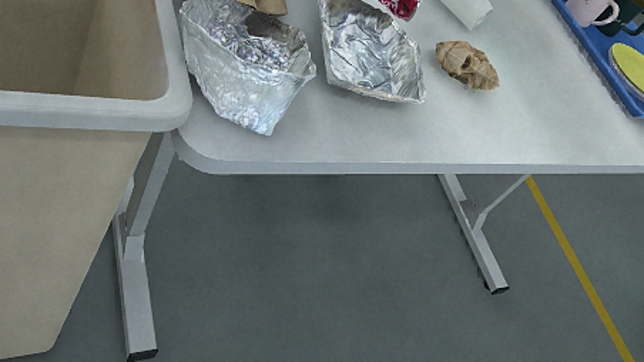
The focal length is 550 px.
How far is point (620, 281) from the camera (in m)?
2.083
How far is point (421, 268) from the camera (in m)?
1.628
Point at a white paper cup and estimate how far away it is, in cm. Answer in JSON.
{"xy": [475, 9], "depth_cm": 98.0}
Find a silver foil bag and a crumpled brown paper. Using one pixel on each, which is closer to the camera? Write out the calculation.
Silver foil bag: at (218, 30), depth: about 65.8 cm
Crumpled brown paper: at (456, 59), depth: about 83.9 cm
Comparison: 65.8 < 83.9
Closer to the camera: silver foil bag
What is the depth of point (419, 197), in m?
1.809
